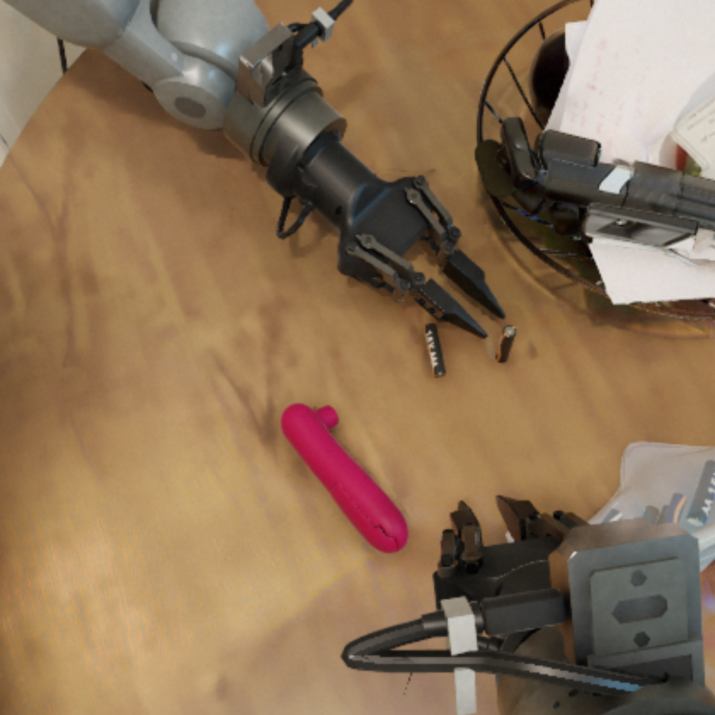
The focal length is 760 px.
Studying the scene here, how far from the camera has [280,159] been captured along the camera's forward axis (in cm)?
57.3

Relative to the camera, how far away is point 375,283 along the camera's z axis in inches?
23.23

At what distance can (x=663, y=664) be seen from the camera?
0.718 ft

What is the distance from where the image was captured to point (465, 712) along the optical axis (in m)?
0.226

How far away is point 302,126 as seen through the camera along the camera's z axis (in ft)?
1.857

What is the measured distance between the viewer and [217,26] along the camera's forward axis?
1.841 feet

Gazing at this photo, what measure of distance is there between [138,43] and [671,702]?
0.510 metres

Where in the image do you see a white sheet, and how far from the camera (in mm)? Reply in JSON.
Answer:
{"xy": [634, 91], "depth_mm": 544}

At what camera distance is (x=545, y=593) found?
0.226 metres

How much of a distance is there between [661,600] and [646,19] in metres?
0.470

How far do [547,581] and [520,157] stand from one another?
12.95 inches

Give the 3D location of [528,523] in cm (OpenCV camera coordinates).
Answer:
(9.4, 9.1, 40.3)

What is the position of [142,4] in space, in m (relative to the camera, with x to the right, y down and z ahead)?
(-0.138, -0.227, 0.544)

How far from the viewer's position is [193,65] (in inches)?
22.27

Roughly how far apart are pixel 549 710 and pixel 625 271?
36.7 cm

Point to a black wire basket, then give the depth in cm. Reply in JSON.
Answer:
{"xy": [700, 314], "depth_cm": 50.0}

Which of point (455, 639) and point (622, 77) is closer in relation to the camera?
point (455, 639)

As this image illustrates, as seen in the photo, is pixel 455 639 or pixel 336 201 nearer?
pixel 455 639
